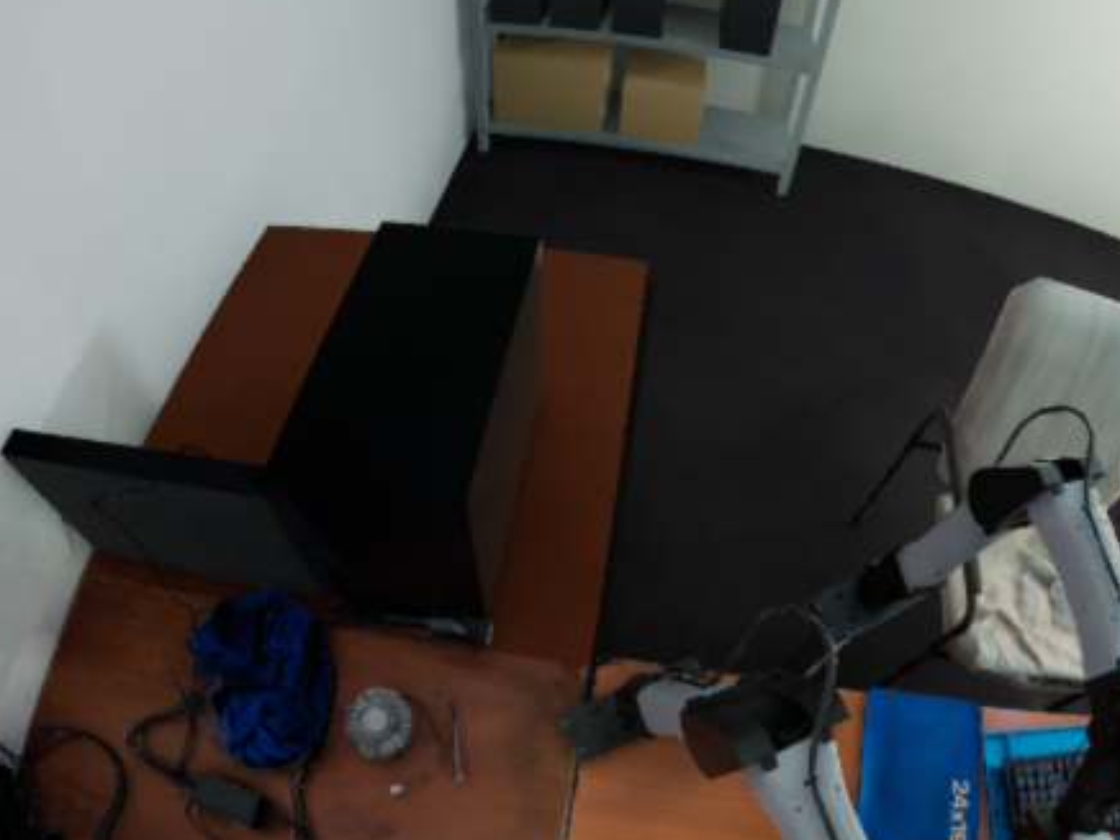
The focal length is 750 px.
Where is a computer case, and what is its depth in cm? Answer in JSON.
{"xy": [425, 461], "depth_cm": 73.7}
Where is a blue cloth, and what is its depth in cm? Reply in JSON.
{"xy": [255, 692], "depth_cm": 88.4}
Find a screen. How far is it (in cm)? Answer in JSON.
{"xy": [235, 517], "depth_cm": 81.0}
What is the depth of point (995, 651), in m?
1.29
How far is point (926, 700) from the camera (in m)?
0.96
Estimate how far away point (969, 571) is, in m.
1.25
